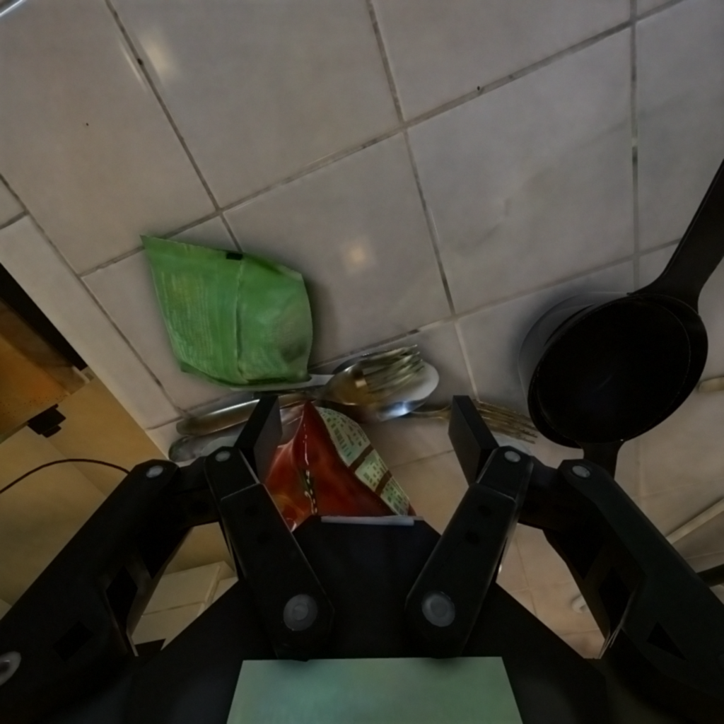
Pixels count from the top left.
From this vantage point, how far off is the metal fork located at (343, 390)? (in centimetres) About 20.7 cm.
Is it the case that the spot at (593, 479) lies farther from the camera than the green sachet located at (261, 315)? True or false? False.
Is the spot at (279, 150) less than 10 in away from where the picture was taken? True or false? True.
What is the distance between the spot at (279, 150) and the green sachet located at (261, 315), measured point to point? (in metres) About 0.089 m.
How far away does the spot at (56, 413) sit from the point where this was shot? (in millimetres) About 434 mm.
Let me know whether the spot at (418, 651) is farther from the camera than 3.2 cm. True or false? True.
